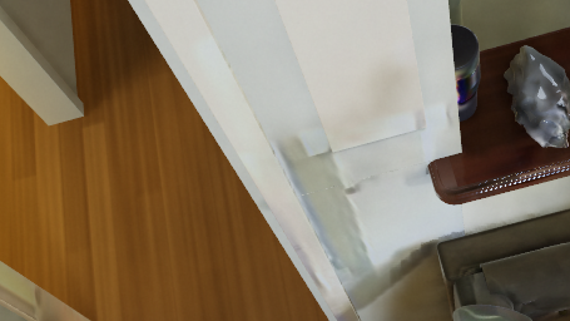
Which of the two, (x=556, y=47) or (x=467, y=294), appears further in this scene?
(x=467, y=294)

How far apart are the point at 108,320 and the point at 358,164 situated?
1.467 metres

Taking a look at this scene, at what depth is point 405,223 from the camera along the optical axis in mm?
1704

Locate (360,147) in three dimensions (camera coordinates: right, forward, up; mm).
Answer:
(120, 1396, 21)

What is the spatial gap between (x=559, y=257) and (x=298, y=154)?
2.096 feet

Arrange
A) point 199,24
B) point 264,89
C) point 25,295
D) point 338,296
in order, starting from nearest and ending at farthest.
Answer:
point 199,24 < point 264,89 < point 338,296 < point 25,295

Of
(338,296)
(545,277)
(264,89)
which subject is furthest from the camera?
(338,296)

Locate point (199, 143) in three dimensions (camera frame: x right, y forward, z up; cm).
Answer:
(-27.8, 287.7, 5.5)

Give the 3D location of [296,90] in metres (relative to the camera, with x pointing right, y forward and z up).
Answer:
(0.016, 1.217, 0.097)

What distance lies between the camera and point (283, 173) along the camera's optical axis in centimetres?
140.1

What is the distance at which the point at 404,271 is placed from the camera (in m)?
1.940

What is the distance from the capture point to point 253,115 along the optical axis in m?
1.231

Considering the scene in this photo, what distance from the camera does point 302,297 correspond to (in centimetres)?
257.1

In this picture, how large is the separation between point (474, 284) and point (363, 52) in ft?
2.441

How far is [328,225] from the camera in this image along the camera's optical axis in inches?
64.63

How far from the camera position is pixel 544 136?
139.6cm

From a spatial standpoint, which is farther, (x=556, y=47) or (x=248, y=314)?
(x=248, y=314)

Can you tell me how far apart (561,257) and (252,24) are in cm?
92.9

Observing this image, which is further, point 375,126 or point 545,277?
point 545,277

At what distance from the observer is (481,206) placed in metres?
1.698

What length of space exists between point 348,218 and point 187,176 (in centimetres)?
127.7

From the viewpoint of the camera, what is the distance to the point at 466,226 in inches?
69.89

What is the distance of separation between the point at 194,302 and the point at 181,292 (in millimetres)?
56
